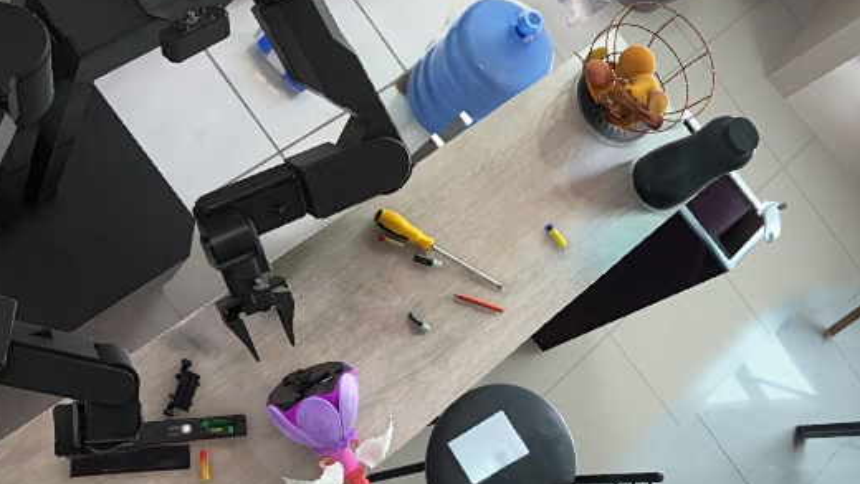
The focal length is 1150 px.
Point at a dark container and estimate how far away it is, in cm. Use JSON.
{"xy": [731, 147], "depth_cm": 201.5}
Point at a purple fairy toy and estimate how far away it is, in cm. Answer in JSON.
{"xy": [334, 403], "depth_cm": 167.8}
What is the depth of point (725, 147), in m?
2.020
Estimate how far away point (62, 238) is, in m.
2.472
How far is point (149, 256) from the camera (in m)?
2.546
